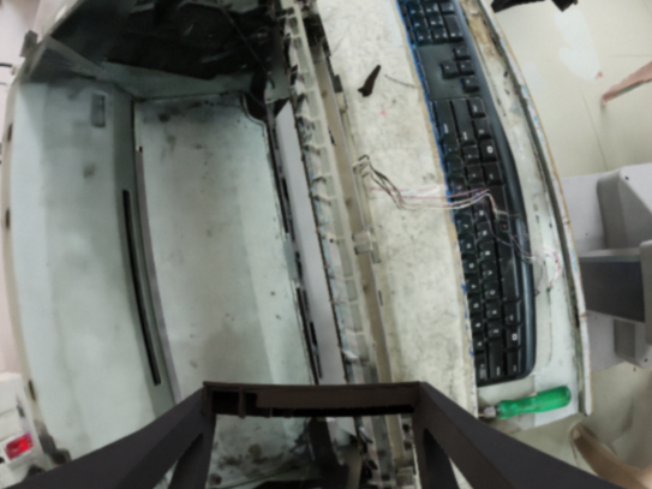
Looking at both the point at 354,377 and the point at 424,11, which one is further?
the point at 424,11

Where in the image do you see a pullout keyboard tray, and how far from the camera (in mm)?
(554, 358), 340 mm

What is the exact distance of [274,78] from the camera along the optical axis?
0.823 ft

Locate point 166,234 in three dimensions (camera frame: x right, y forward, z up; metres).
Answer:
(-0.103, 0.227, 0.006)

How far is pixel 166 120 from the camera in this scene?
0.24 m

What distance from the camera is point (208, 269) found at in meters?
0.23

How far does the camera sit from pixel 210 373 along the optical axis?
226mm

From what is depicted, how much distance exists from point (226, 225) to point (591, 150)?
124.1 cm

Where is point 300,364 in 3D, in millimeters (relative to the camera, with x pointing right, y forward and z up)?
(-16, 237, -79)

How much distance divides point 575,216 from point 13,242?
1003 mm

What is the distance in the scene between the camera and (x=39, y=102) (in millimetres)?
160

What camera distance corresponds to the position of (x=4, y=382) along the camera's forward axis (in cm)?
25.7

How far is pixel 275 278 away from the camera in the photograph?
9.54 inches

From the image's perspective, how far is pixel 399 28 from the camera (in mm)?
286

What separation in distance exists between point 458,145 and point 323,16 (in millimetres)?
180

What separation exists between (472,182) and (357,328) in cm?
26.9

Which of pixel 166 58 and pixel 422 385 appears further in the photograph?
pixel 166 58

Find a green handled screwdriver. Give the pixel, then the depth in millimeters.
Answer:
(503,412), 328 millimeters

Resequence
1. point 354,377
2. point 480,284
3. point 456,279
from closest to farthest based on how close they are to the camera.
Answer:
point 354,377 → point 456,279 → point 480,284
